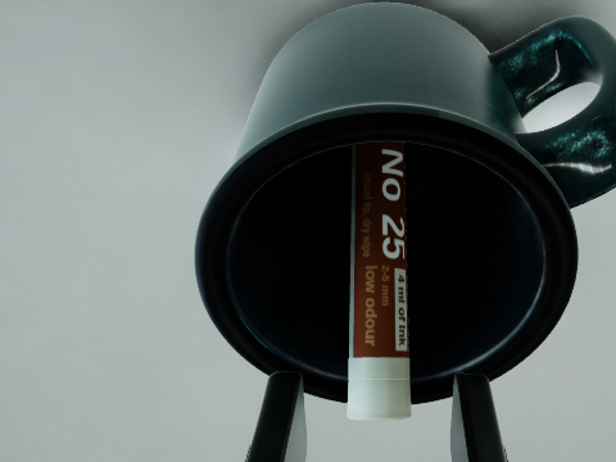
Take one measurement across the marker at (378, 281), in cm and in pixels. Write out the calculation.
Physical size ~ 1.7 cm
Opposite edges: (350, 281), (406, 281)
Size in the image = 406 - 350 = 56 px
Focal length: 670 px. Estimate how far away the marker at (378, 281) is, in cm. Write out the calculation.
Distance from the camera = focal length * physical size / size in the image = 670 * 1.7 / 56 = 20.3 cm
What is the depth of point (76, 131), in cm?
26.0
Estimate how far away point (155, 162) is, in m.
0.269
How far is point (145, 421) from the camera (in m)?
0.367
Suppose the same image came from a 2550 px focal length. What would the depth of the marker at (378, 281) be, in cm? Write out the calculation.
Distance from the camera = focal length * physical size / size in the image = 2550 * 1.7 / 56 = 77.4 cm
